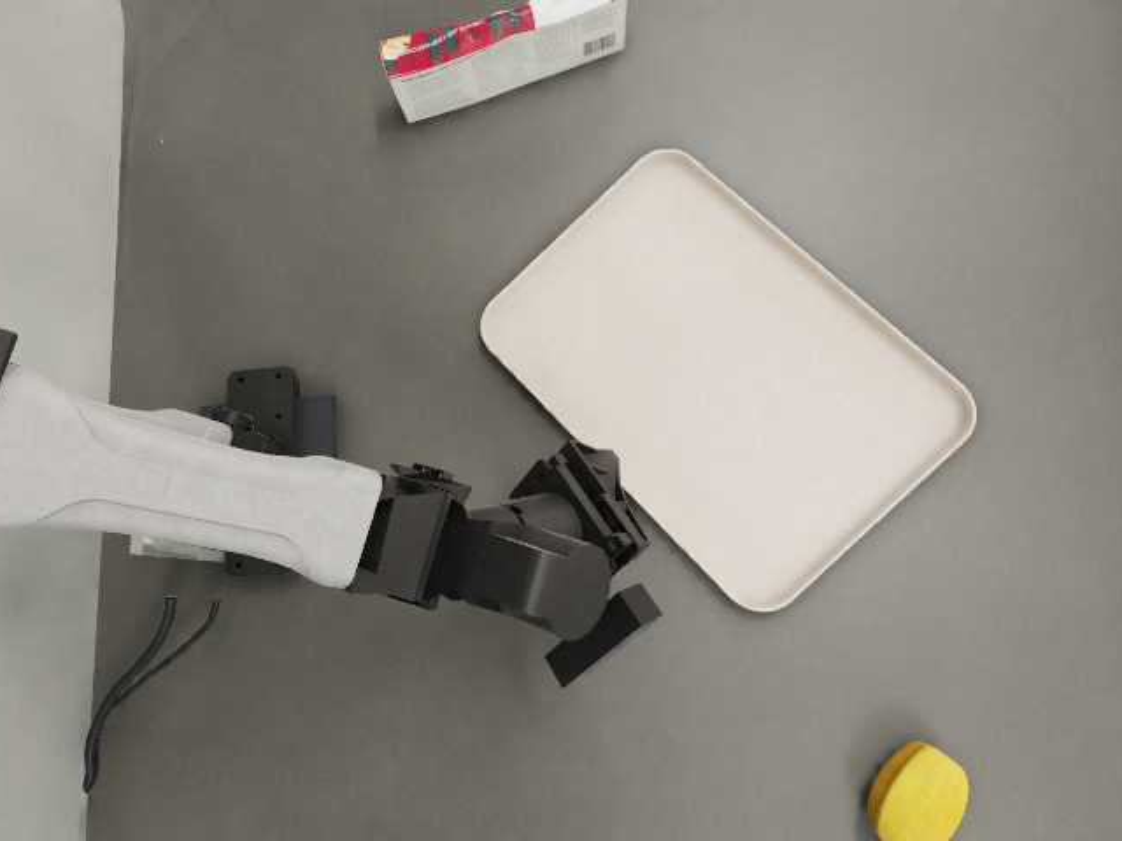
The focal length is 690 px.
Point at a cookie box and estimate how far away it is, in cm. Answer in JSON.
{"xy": [493, 65], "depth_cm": 67.7}
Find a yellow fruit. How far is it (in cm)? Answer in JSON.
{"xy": [908, 784], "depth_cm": 51.5}
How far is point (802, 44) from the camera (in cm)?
66.7
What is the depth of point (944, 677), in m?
0.560
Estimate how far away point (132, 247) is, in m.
0.768
